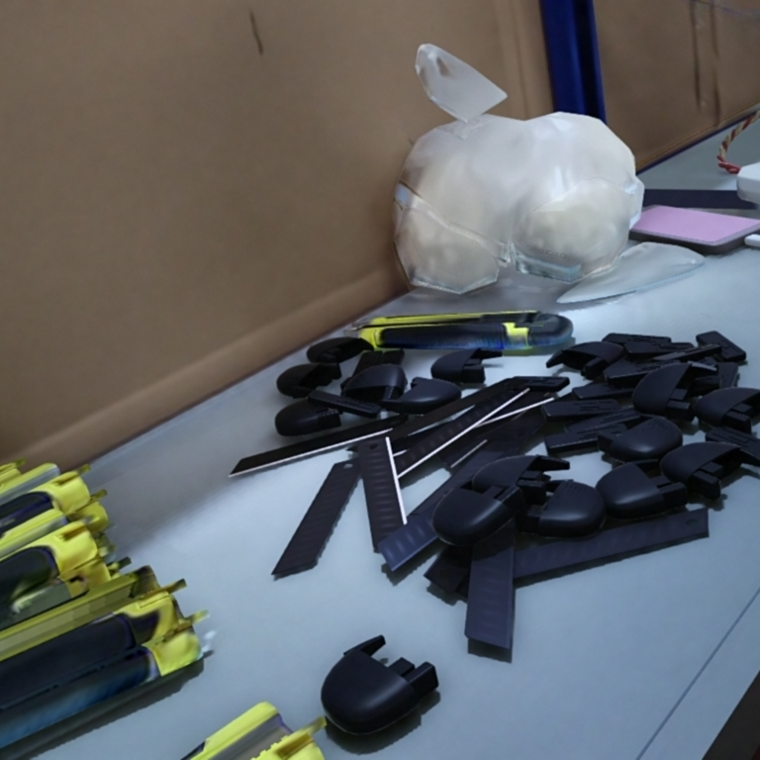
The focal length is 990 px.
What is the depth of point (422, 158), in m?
0.683
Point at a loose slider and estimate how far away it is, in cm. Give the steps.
Location: (317, 395)
Endpoints: (307, 395), (380, 413)
Apparent size = √((380 - 307)² + (413 - 395)²) = 75 px
True size ≈ 4.3 cm
Depth = focal length · true size / apparent size = 990 · 4.3 / 75 = 56.8 cm
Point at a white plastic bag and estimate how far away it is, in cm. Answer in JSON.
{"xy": [545, 218], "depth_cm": 67.9}
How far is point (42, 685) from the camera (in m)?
0.353
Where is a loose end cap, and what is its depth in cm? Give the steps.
Location: (374, 687)
Endpoints: (335, 724), (402, 657)
Apparent size = √((402 - 335)² + (724 - 657)²) = 95 px
True size ≈ 3.2 cm
Depth = focal length · true size / apparent size = 990 · 3.2 / 95 = 33.3 cm
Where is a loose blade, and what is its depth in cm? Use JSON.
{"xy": [455, 425], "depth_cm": 51.5}
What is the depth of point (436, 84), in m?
0.616
